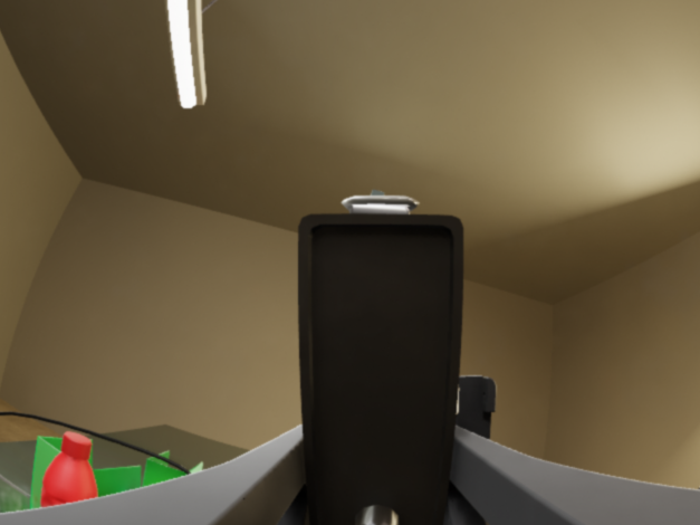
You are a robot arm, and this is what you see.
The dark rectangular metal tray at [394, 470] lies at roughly 0.058 m from the camera.
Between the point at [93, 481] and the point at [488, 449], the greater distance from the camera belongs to the point at [93, 481].
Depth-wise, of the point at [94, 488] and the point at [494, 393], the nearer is the point at [494, 393].
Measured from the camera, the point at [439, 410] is 0.058 m away.
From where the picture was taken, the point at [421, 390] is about 0.058 m away.
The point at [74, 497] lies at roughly 0.257 m from the camera.
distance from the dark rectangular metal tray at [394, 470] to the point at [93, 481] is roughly 0.463 m
